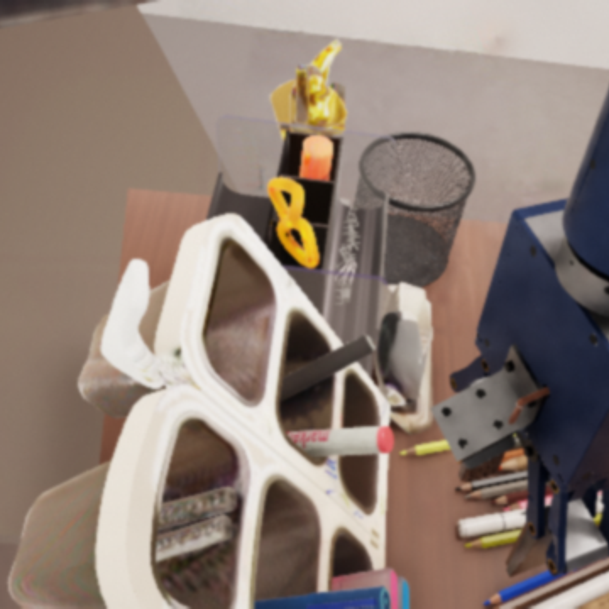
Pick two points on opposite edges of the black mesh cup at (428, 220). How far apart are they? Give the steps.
True size ≈ 12.2 cm
Endpoints: (426, 285), (432, 135)
Apparent size = √((432 - 426)² + (285 - 135)²) = 150 px
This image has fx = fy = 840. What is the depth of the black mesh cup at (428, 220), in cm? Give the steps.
Distance = focal length · true size / apparent size = 840 · 12.2 / 150 = 68.3 cm
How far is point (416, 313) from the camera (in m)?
0.628
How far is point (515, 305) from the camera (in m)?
0.332
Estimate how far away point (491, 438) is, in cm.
33.6
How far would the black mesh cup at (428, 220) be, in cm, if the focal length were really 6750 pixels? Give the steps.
Distance = focal length · true size / apparent size = 6750 · 12.2 / 150 = 549.0 cm
